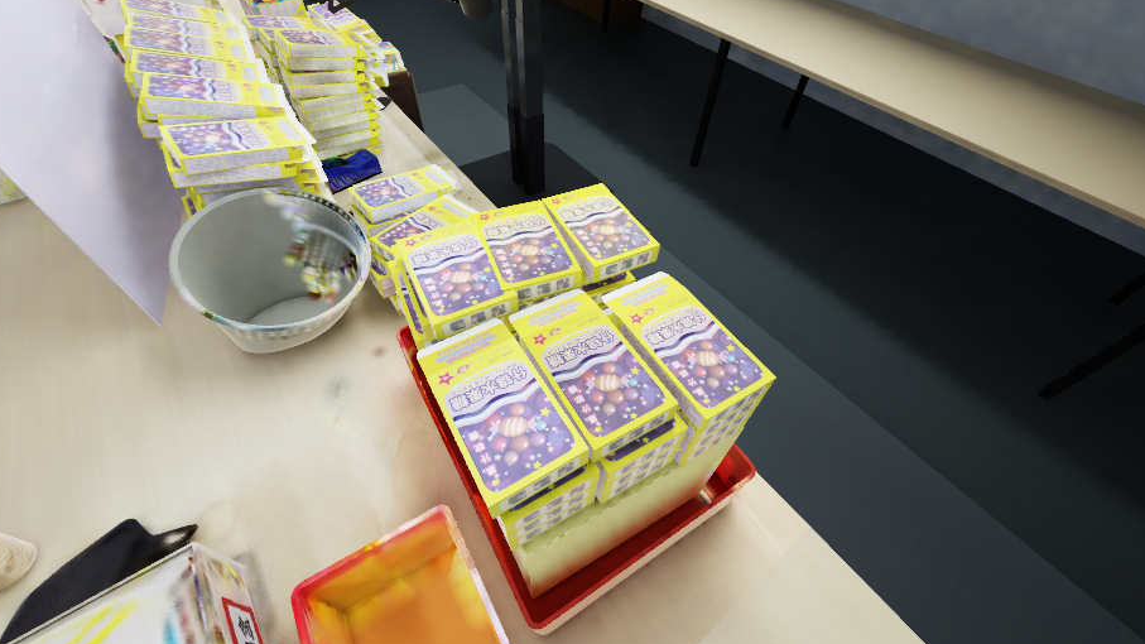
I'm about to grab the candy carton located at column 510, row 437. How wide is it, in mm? 97 millimetres
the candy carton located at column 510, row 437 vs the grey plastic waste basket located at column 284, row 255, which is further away the grey plastic waste basket
